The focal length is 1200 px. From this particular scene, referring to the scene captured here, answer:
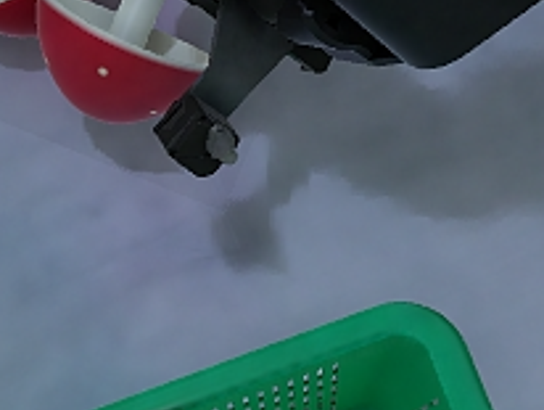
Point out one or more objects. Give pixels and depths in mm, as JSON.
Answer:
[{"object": "red mushroom", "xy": [128, 85], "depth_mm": 586}, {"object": "green basket", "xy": [384, 374], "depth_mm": 591}]

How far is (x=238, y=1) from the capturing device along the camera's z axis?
0.540 metres

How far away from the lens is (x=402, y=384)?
588 millimetres

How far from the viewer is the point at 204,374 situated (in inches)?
21.21

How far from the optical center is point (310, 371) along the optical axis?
1.800ft

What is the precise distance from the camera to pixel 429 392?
0.558 meters

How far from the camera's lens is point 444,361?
1.783 ft

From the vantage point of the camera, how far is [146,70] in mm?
580
